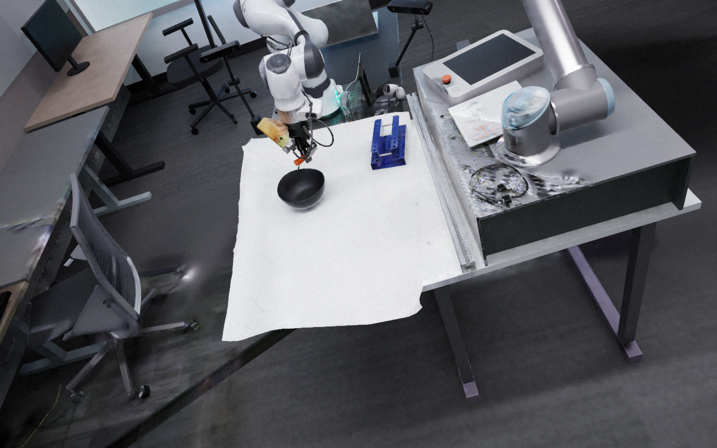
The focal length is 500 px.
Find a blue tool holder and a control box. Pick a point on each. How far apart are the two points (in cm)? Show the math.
Blue tool holder: pixel (392, 152), depth: about 171.8 cm
Control box: pixel (470, 65), depth: about 158.2 cm
Gap in the image plane: about 35.1 cm
Depth gap = 171.8 - 158.2 = 13.6 cm
Straight-line distance = sqrt(gap in the image plane^2 + depth gap^2) = sqrt(35.1^2 + 13.6^2) = 37.6 cm
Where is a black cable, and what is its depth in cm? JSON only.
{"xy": [504, 199], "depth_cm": 120.7}
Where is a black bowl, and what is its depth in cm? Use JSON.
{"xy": [307, 194], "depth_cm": 176.5}
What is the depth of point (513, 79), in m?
1.523
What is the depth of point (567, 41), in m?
1.242
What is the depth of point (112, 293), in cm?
219.6
